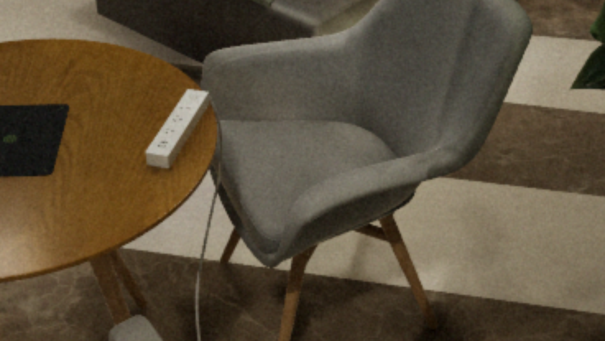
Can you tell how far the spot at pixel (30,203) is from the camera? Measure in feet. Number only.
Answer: 5.5
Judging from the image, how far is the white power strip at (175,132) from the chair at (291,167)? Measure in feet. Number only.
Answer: 1.5
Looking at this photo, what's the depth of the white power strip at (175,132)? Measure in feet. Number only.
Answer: 5.9
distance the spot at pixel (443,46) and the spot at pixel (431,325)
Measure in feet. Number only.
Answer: 2.5
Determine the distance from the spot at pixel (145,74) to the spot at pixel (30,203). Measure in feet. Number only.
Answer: 1.6
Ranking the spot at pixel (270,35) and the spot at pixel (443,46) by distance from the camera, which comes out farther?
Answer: spot at pixel (270,35)
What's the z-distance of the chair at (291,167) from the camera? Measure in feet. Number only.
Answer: 7.3
